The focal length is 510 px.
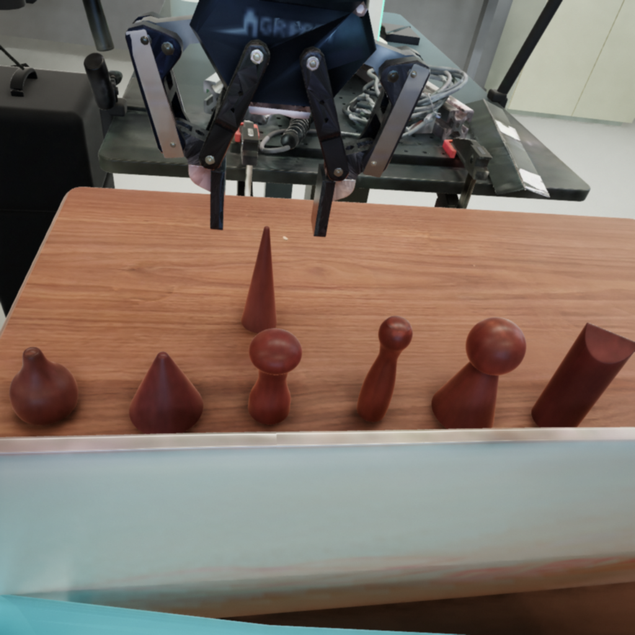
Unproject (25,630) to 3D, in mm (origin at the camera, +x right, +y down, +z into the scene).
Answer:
(-113, 121, 197)

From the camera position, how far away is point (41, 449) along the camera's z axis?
0.08 meters

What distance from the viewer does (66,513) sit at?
111mm

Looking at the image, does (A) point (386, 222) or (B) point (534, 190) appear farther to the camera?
(B) point (534, 190)

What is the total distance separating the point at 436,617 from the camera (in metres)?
0.36

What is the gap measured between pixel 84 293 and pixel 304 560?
0.26 metres

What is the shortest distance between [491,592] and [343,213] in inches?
13.10

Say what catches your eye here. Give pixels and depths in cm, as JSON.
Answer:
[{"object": "dark red tall thin cone", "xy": [261, 281], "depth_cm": 32.3}, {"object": "dark red tall cylinder", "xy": [580, 386], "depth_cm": 28.4}, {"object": "dark red large pawn", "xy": [479, 386], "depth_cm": 28.6}, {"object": "dark red short cone", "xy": [168, 409], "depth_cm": 26.8}]

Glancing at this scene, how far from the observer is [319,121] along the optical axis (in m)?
0.25

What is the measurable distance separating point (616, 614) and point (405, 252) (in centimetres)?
32.0

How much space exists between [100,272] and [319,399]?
0.19 meters

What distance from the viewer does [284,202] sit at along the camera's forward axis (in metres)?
0.49

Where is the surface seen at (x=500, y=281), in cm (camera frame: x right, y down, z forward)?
(15.6, -3.1, 43.5)

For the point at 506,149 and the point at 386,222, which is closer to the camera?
the point at 386,222

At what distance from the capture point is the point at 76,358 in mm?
306

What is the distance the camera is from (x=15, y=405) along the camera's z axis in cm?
26.0

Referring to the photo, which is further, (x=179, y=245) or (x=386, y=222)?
(x=386, y=222)

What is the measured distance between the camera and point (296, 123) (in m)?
0.57
